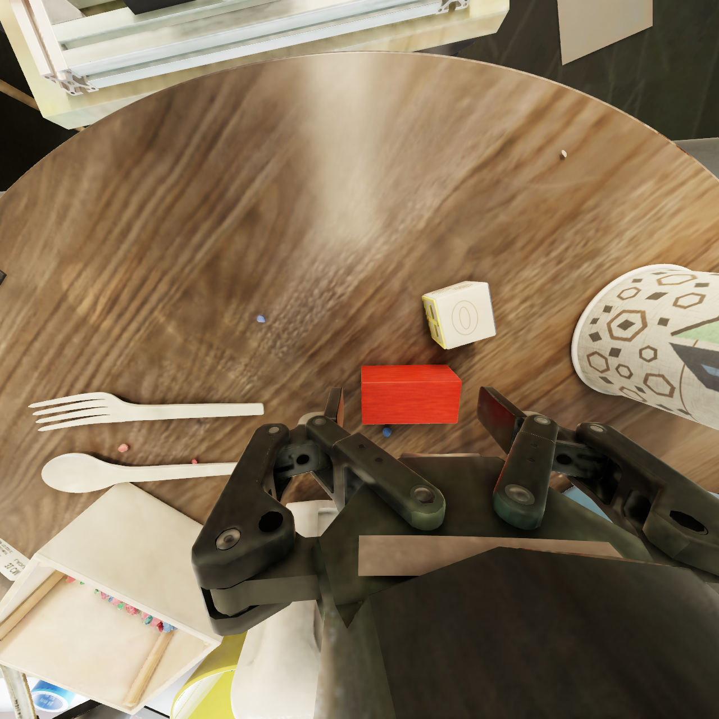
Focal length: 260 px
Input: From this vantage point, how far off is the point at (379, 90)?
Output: 13.6cm
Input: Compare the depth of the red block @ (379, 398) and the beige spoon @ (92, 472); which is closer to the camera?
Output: the red block
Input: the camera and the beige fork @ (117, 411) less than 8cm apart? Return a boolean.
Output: false
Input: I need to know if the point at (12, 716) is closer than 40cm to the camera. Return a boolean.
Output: false
